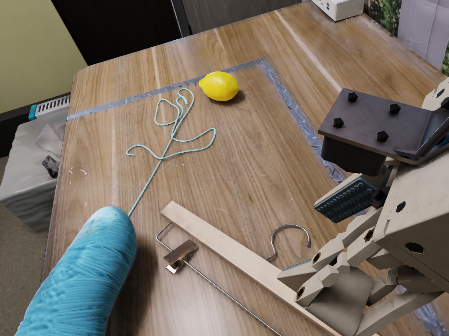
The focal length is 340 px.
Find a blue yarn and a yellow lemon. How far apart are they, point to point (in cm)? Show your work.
Blue yarn: at (87, 288), depth: about 36.2 cm
Yellow lemon: at (221, 88), depth: about 64.9 cm
Offset across the image: about 31.6 cm
Depth offset = 64.9 - 36.2 = 28.7 cm
Straight-line distance = sqrt(offset across the image^2 + depth offset^2) = sqrt(31.6^2 + 28.7^2) = 42.7 cm
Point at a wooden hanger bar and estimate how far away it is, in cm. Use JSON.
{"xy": [258, 275], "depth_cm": 42.2}
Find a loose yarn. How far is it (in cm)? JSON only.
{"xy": [183, 97], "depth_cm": 72.3}
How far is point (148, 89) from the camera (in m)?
0.78
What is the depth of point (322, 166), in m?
0.53
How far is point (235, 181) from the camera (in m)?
0.55
